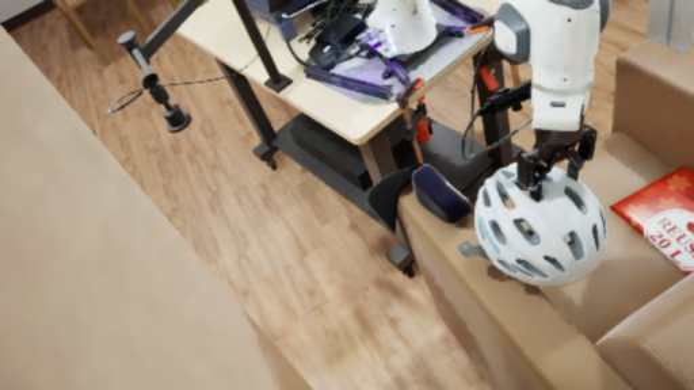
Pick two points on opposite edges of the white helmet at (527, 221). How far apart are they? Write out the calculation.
Real span ≈ 22.7 cm
Edges: (477, 202), (605, 250)
Apparent span = √((605 - 477)² + (250 - 202)²) = 137 px
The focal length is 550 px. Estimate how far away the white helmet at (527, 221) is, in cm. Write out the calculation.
Depth = focal length · real span / apparent span = 550 · 22.7 / 137 = 91.1 cm
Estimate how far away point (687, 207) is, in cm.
126.7
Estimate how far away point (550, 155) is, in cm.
89.8
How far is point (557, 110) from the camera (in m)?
0.793
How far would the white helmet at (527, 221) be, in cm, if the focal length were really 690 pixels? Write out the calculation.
Depth = focal length · real span / apparent span = 690 · 22.7 / 137 = 114.3 cm
